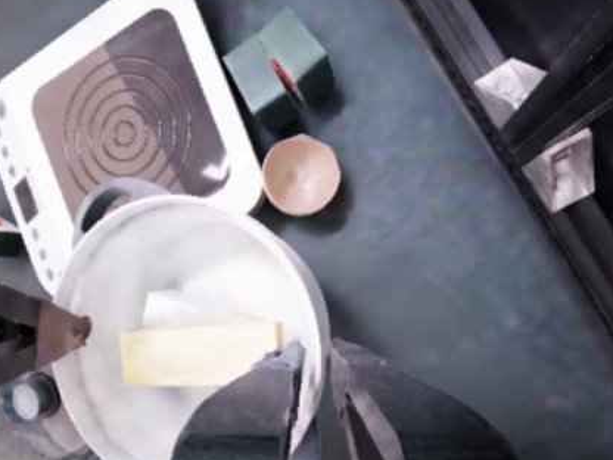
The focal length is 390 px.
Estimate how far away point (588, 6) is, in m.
0.137
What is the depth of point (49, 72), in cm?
25.1
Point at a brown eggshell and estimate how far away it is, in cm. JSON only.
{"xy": [302, 190], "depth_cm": 24.1}
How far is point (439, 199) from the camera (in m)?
0.222
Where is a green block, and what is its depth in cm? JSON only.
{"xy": [276, 114], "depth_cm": 22.3}
